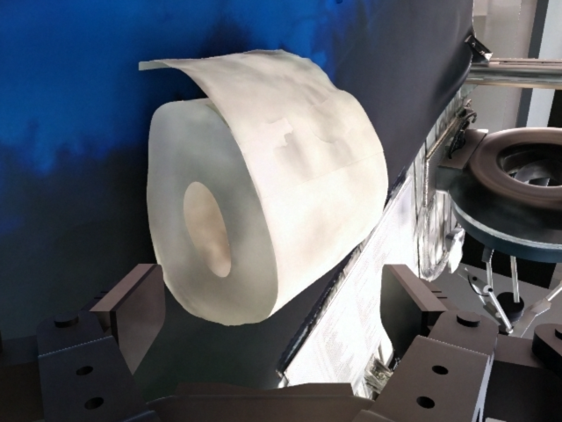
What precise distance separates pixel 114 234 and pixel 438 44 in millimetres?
469

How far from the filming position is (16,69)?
152 mm

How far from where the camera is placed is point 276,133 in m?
0.17

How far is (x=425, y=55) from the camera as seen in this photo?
1.547ft

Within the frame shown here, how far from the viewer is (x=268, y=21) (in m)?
0.25

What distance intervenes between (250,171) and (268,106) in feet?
0.12

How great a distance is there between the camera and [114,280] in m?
0.21

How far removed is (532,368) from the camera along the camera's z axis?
8.0 centimetres

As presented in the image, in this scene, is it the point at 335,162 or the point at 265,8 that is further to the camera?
the point at 265,8

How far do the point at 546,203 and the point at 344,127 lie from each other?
1.353 ft

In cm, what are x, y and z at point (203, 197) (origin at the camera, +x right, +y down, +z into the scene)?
(-4.0, -0.7, 20.0)

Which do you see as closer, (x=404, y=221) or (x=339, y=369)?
(x=339, y=369)

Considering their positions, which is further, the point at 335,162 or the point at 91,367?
the point at 335,162

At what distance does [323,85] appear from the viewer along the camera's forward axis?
0.728 ft

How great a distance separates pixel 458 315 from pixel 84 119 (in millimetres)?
170

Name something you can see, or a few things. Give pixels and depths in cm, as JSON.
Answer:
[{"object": "white toilet paper", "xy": [285, 163], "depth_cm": 17.0}]

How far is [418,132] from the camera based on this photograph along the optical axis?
0.52 metres

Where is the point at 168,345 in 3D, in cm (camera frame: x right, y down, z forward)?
(-7.3, 8.7, 25.1)
